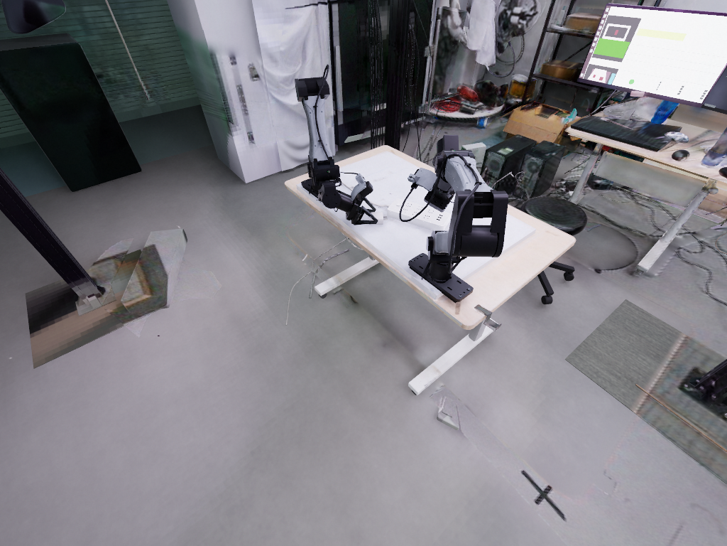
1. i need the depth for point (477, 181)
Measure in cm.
About 63.7 centimetres.
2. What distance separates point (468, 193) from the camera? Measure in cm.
About 60.9 centimetres.
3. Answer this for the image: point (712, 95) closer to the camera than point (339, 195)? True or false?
False.
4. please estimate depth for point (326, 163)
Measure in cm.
About 104.6 centimetres.
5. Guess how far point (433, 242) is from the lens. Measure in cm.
About 90.1 centimetres.
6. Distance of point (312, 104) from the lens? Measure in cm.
About 97.3 centimetres.
